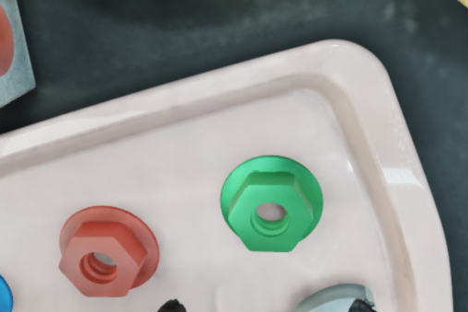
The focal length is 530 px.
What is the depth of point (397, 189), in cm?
16.5
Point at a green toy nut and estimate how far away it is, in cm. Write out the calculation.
Location: (243, 217)
Opposite edges: (239, 165), (304, 238)
Apparent span = √((304 − 239)² + (238 − 165)²) = 98 px
Physical span ≈ 3.1 cm
Depth = focal length × physical span / apparent span = 530 × 3.1 / 98 = 16.8 cm
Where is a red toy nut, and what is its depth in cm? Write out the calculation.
Location: (131, 234)
Opposite edges: (60, 251), (158, 251)
Apparent span = 158 − 60 = 98 px
Physical span ≈ 3.4 cm
Depth = focal length × physical span / apparent span = 530 × 3.4 / 98 = 18.4 cm
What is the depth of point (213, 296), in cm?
19.7
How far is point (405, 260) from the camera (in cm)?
17.9
